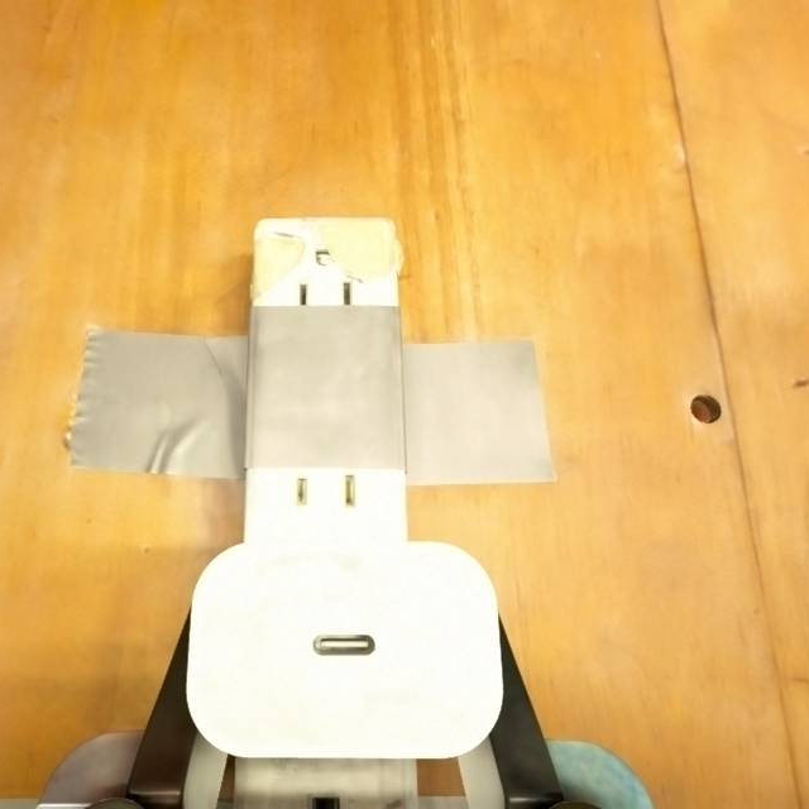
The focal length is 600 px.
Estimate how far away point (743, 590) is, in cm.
17.5
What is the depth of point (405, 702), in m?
0.078
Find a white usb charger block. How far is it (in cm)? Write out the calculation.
Location: (320, 655)
Edges: (189, 649), (500, 649)
Apparent size = 500 - 189 = 311 px
Real size ≈ 4.2 cm
Depth = focal length * real size / apparent size = 600 * 4.2 / 311 = 8.1 cm
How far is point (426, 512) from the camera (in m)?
0.181
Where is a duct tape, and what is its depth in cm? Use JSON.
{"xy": [348, 403], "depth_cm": 16.2}
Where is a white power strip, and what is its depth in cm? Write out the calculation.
Location: (291, 253)
Edges: (252, 261), (402, 261)
Apparent size = 402 - 252 = 150 px
Real size ≈ 4.4 cm
Depth = focal length * real size / apparent size = 600 * 4.4 / 150 = 17.6 cm
